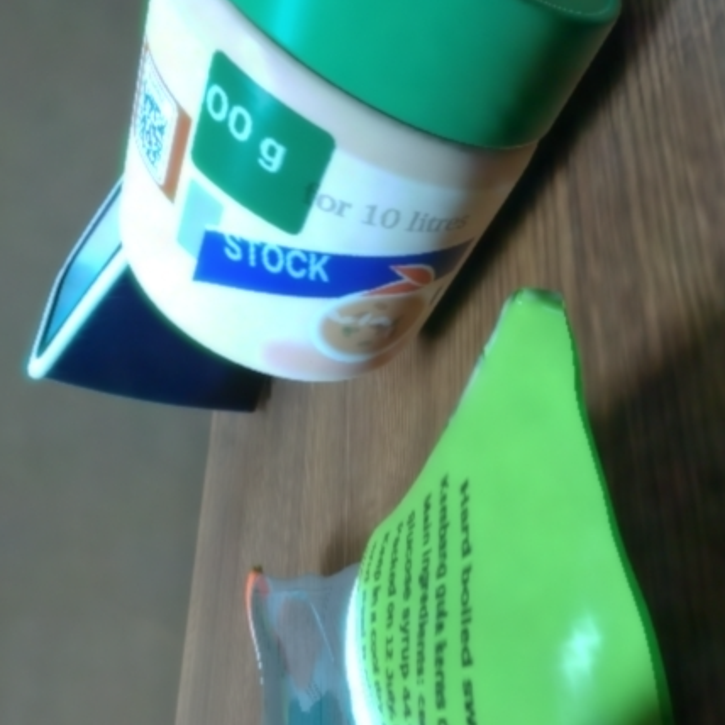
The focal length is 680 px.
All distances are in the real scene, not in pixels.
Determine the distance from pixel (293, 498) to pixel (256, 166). Best guess: 16 cm.
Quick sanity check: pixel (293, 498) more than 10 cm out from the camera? Yes
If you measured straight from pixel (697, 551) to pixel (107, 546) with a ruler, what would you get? It's about 42 cm.
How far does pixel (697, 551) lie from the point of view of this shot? About 7 cm.
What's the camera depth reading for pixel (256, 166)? 11 cm or so.
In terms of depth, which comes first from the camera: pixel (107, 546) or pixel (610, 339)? Pixel (610, 339), it seems.
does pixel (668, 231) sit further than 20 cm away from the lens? No
